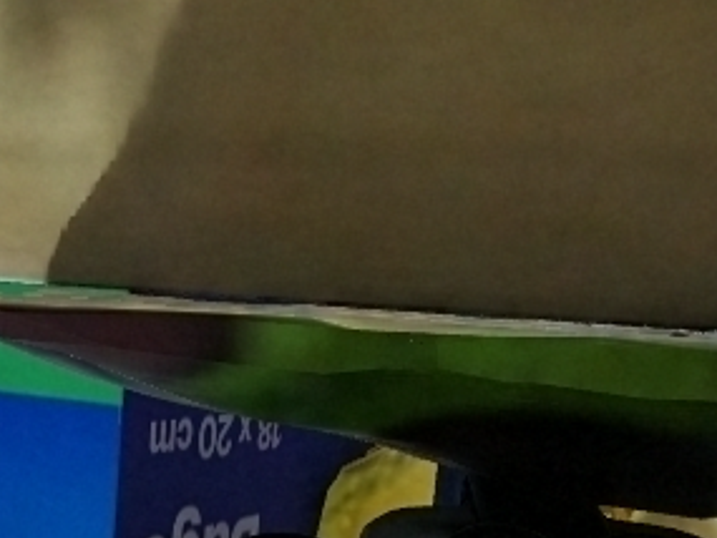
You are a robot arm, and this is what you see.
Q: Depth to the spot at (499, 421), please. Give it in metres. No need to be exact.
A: 0.12 m
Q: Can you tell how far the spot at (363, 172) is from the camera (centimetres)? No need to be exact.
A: 15 cm
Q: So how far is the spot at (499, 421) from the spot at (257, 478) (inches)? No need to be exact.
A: 8 in
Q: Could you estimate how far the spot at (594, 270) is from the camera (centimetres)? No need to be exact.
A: 14 cm
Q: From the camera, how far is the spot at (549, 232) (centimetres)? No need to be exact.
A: 14 cm
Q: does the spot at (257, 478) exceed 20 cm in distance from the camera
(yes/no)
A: yes
